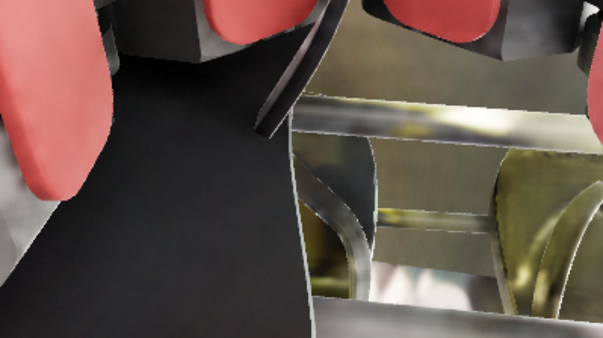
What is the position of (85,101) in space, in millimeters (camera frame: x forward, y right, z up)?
(84, -30, 9)

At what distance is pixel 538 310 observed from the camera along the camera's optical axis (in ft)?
0.878

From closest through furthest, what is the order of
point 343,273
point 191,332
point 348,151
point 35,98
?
point 35,98
point 191,332
point 343,273
point 348,151

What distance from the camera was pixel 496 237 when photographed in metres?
0.334

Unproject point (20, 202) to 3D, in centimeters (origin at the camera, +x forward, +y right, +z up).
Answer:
(7.3, -3.2, -0.4)

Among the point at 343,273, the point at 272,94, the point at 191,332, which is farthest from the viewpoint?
the point at 343,273

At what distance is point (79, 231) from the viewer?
0.108 metres

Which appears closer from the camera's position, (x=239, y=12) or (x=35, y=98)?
(x=35, y=98)

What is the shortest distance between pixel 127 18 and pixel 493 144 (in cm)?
11.6

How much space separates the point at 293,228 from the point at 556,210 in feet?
0.886

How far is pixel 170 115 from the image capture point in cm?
12.8

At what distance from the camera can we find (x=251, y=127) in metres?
0.133

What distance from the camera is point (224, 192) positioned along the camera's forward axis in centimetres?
12.1

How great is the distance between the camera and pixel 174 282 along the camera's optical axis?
0.351 feet

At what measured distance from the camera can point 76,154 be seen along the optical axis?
0.267ft

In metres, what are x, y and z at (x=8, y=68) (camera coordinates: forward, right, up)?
(0.065, -0.030, 0.011)

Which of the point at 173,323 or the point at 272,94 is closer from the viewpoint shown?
the point at 173,323

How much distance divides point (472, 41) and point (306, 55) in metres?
0.035

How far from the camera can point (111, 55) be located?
4.62 inches

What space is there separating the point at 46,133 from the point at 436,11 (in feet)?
0.262

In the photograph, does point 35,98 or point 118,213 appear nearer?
point 35,98

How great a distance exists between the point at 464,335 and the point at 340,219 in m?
0.170

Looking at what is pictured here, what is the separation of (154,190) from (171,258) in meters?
0.015
